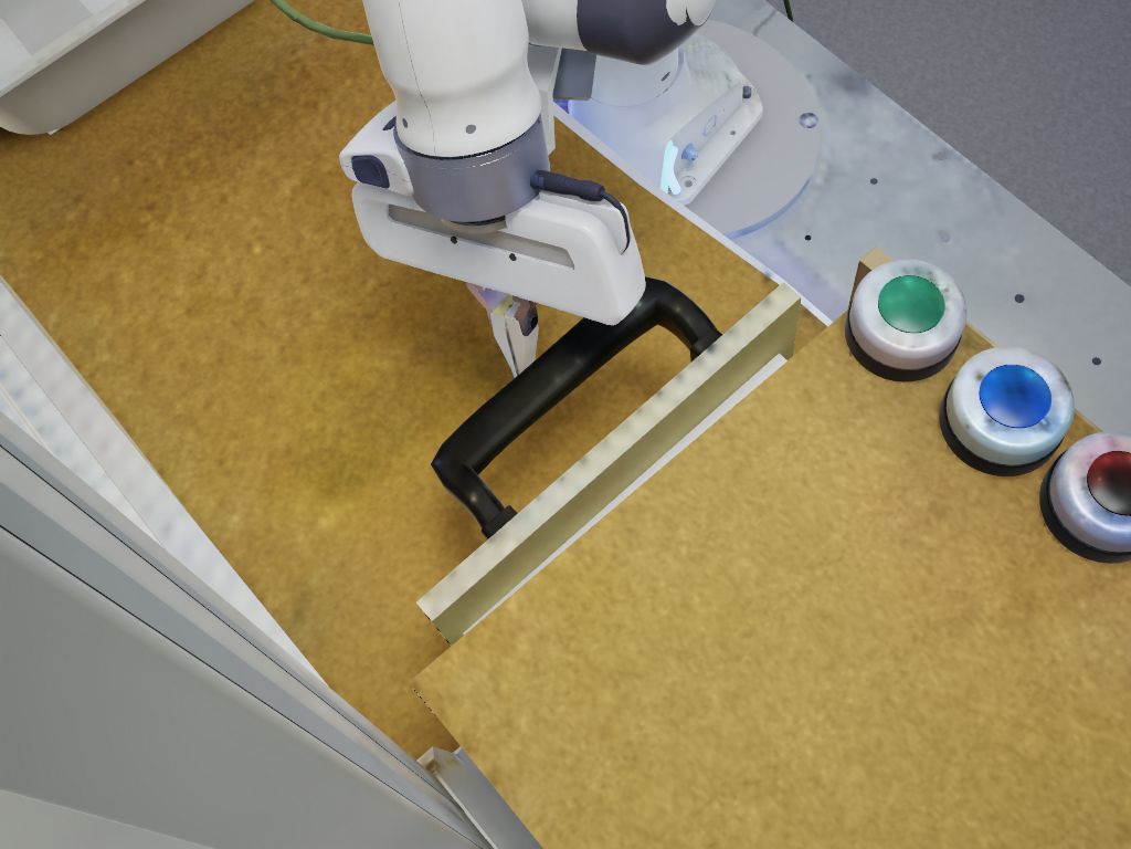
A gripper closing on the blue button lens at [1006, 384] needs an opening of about 3.9 centimeters.
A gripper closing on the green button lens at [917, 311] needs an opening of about 3.9 centimeters.
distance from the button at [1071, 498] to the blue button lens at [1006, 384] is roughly 7.5 centimeters
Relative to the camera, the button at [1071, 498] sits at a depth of 69.9 centimeters.
